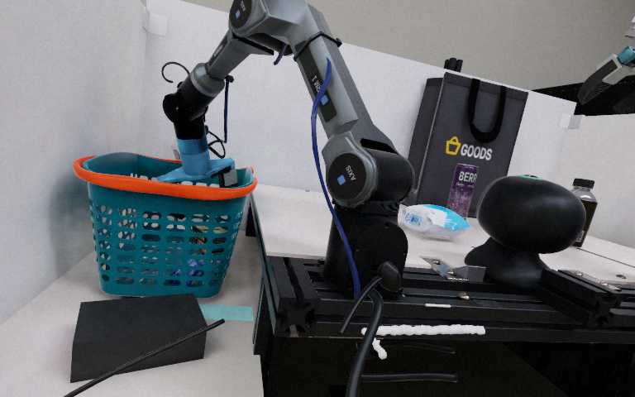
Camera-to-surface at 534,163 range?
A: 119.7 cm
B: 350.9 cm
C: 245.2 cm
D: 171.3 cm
A

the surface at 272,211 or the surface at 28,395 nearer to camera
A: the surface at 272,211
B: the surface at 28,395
B

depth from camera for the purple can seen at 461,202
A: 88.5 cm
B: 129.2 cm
A

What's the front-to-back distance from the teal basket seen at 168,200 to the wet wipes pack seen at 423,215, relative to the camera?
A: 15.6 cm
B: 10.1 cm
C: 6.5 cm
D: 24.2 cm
A

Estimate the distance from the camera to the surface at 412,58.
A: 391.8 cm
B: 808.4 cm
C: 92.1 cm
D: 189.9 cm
D

